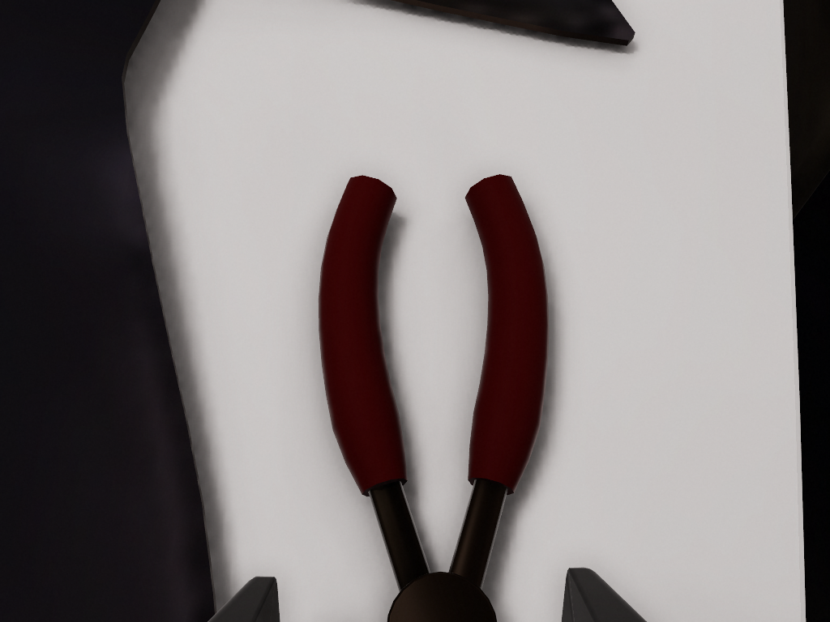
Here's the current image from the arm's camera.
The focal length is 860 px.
Query: how far to the point at (486, 92) from the fingertips
In m, please. Format: JSON
Result: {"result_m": 0.098}
Query: Is the red handled pliers positioned to the left or right of the gripper in this frame? Format: JSON
Result: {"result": "right"}
Query: In this picture, the point at (63, 213) is left of the gripper or right? Format: JSON
Result: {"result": "left"}
Query: Self-check: in my camera frame, up or down to aim at the red handled pliers? Format: JSON
Result: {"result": "up"}
Query: Determine the axial distance between the fingertips and the red handled pliers. In m, please. Format: JSON
Result: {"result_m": 0.035}
